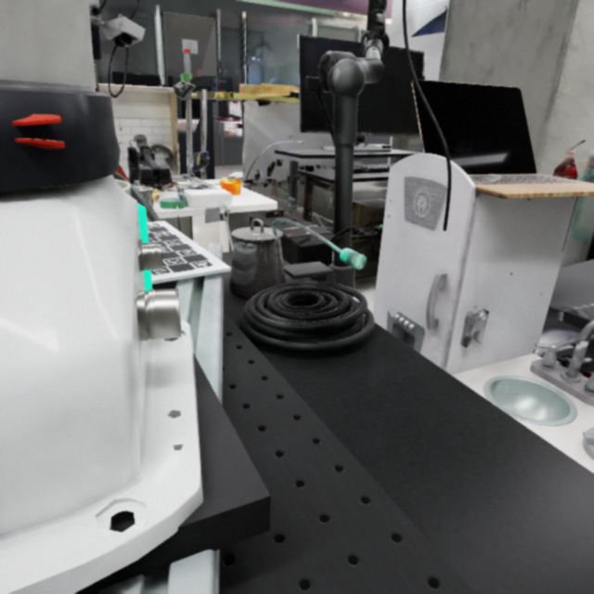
The spot at pixel (578, 442) is less than 100 centimetres from camera, true?
a) Yes
b) No
a)
Okay, the spot at pixel (165, 157) versus the toy tap spout seen at (574, 368): which one's closer to the camera?
a) the toy tap spout seen at (574, 368)
b) the spot at pixel (165, 157)
a)
Between the toy tap spout seen at (574, 368) and the spot at pixel (490, 422), how far is it?
a) 73.7 centimetres
b) 41.3 centimetres
c) 234.2 centimetres
d) 131.4 centimetres
a)
What's the distance to the small pot lid seen at (264, 233) from the camera position?
a) 31.6 centimetres
b) 20.4 centimetres
c) 49.2 centimetres
c)
Does the spot at pixel (464, 476) lie farther from the camera than the spot at pixel (460, 352)?
a) No
b) Yes
a)
In this picture, how far from the camera is the spot at pixel (69, 237)?
a) 16.9 centimetres
b) 8.3 centimetres
a)
Estimate depth: the spot at pixel (546, 387).
a) 302.7 centimetres
b) 139.0 centimetres
c) 94.2 centimetres
d) 205.1 centimetres
c)
